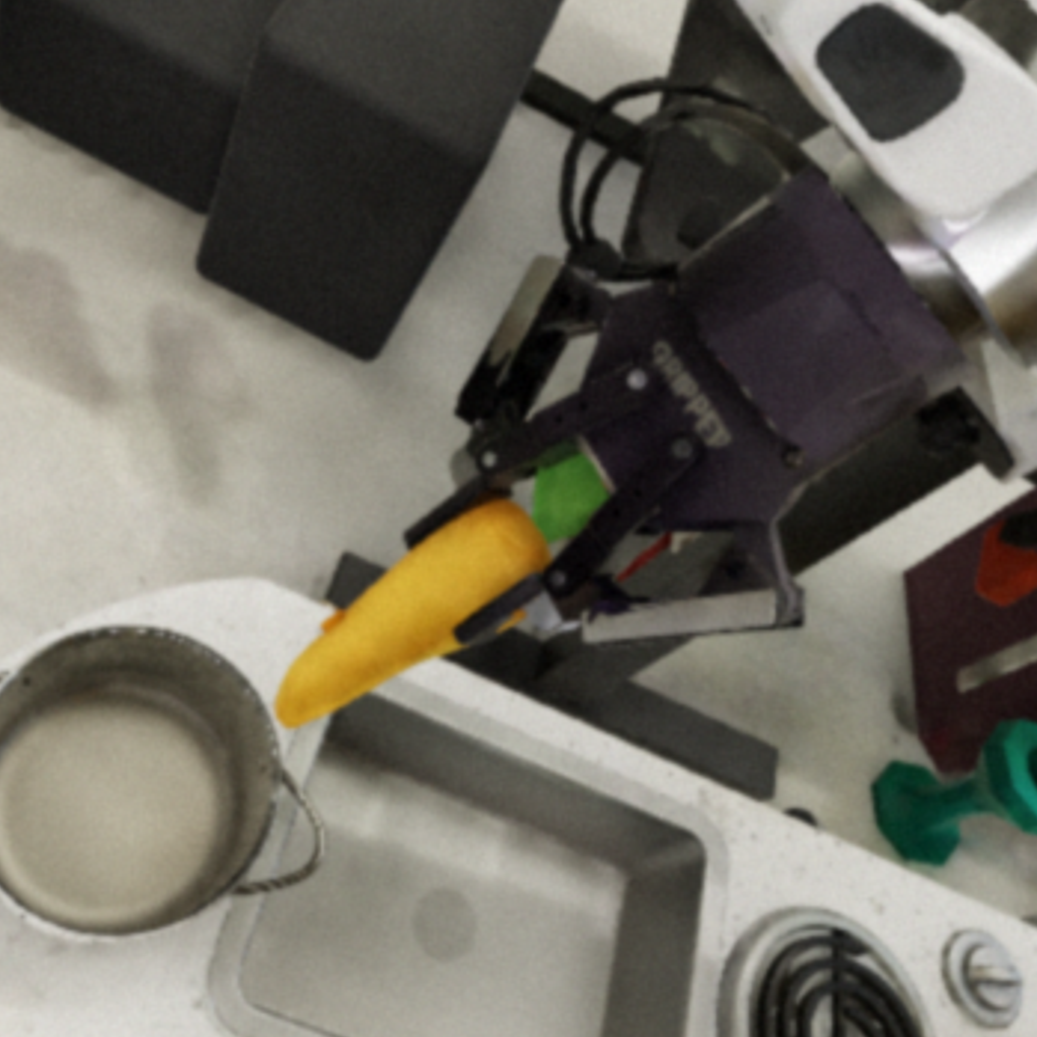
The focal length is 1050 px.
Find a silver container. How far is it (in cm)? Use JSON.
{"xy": [170, 788], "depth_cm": 49.1}
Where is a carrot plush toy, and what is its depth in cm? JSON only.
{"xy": [488, 560], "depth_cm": 34.6}
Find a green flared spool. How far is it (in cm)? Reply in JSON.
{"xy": [1023, 774], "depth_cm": 118.3}
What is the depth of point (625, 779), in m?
0.58
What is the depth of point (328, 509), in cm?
126.1
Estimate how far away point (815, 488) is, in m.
0.81
